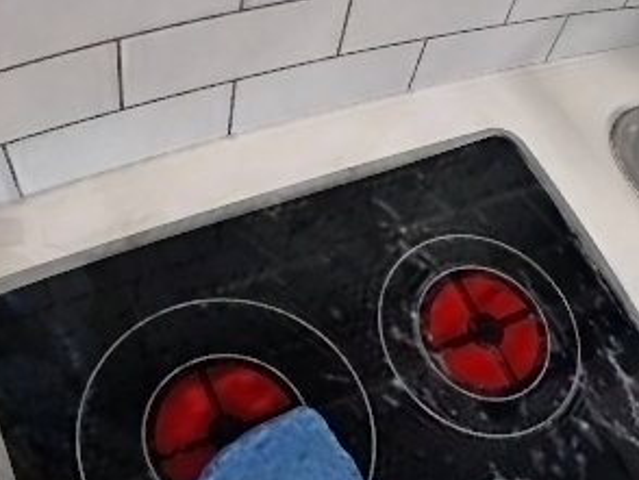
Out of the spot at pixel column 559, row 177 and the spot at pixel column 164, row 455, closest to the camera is the spot at pixel column 164, row 455.
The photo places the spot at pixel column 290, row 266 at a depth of 282 mm.
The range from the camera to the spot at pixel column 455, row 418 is 260 mm.
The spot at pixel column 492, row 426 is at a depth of 261 mm.
